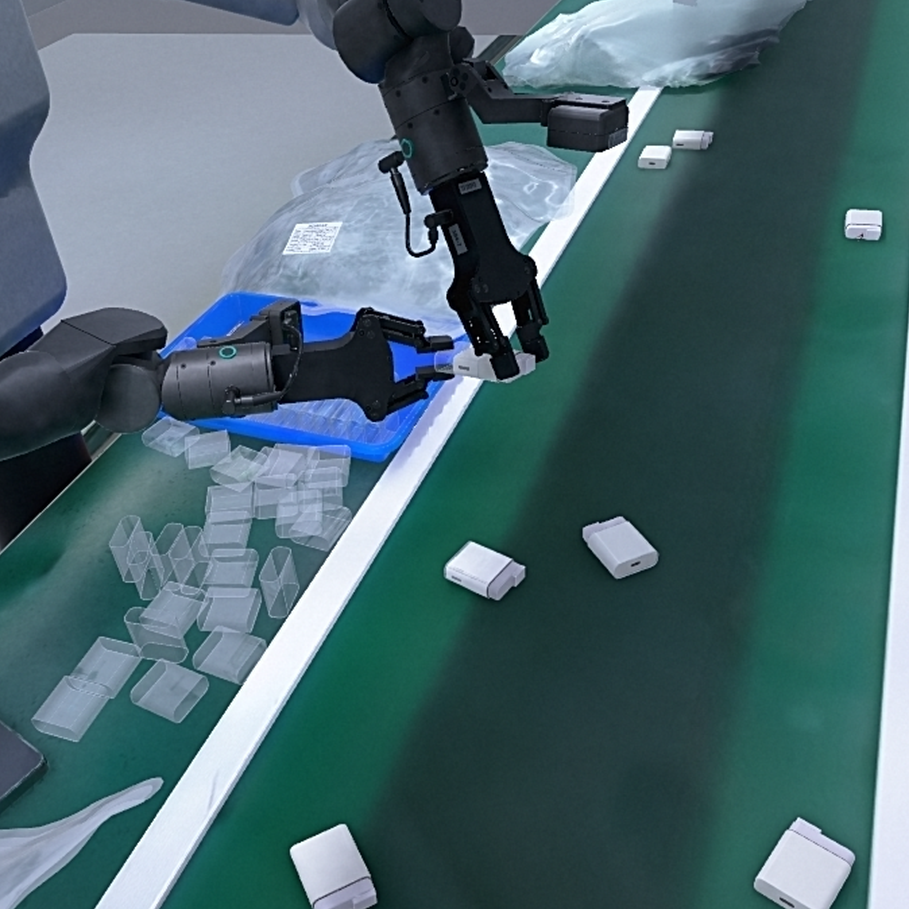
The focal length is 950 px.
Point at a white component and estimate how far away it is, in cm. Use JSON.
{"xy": [813, 881], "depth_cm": 55.7}
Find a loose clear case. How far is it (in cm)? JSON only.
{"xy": [113, 664], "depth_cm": 73.9}
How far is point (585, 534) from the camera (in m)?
0.80
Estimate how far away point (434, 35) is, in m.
0.66
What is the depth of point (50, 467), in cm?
96.9
